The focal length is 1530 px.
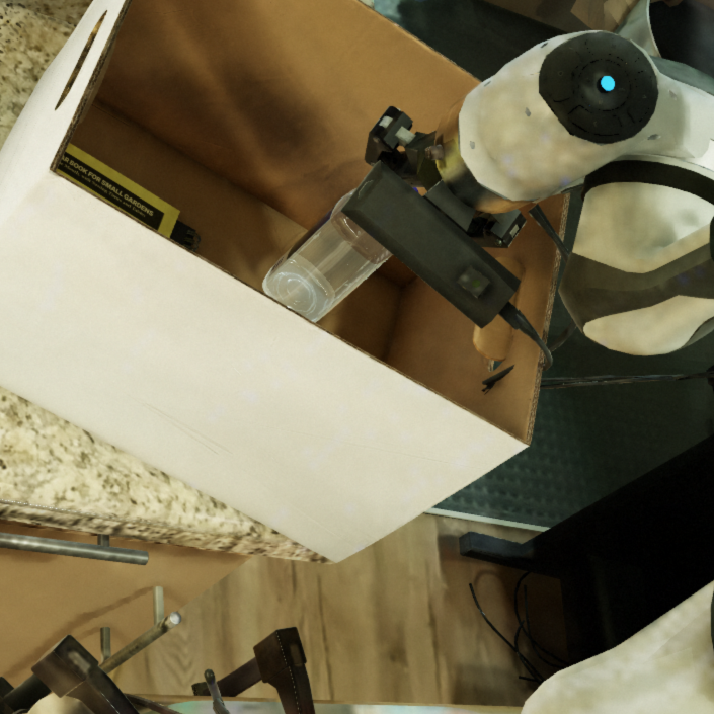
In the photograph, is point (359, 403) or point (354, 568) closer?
point (359, 403)

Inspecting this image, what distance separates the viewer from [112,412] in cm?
116.2

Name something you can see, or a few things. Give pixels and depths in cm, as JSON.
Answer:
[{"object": "drawer handle", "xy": [100, 552], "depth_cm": 124.1}]

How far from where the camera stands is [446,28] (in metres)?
3.116

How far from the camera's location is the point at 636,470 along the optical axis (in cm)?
282.5

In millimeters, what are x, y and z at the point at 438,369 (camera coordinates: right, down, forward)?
(69, 10, 1300)

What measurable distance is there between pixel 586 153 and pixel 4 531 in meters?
0.634

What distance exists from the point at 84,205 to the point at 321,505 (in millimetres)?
345

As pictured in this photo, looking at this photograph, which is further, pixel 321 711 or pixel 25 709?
pixel 321 711

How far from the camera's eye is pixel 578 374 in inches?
112.51

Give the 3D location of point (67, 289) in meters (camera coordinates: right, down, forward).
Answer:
(-0.199, -0.047, 1.050)

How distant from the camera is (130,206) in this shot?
4.154 feet

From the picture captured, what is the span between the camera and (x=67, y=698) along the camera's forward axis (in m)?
0.974

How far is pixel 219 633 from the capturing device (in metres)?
2.177

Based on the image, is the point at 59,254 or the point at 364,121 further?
the point at 364,121

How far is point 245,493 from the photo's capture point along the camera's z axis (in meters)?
1.216

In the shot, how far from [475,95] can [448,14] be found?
7.220ft

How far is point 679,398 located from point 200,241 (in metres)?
1.835
